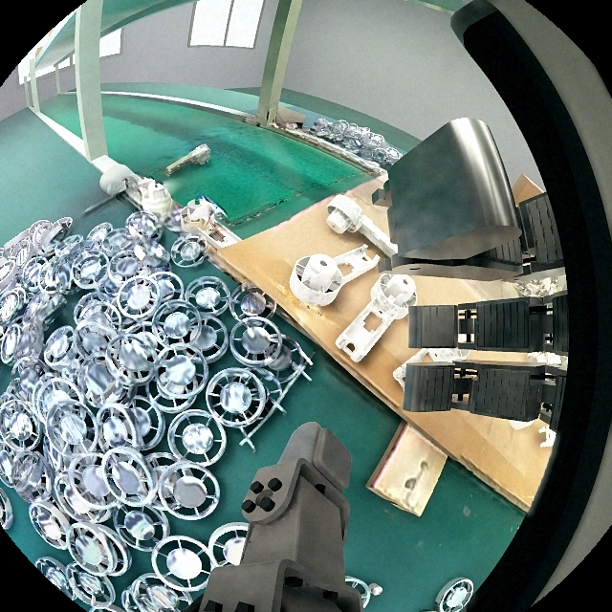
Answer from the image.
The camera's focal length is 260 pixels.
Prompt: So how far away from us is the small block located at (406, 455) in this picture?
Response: The depth is 160 millimeters.

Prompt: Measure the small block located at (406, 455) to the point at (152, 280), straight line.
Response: About 244 millimeters, straight-line.

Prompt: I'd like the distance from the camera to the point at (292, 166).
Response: 448 millimeters, roughly.

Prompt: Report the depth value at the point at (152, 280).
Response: About 189 millimeters from the camera.

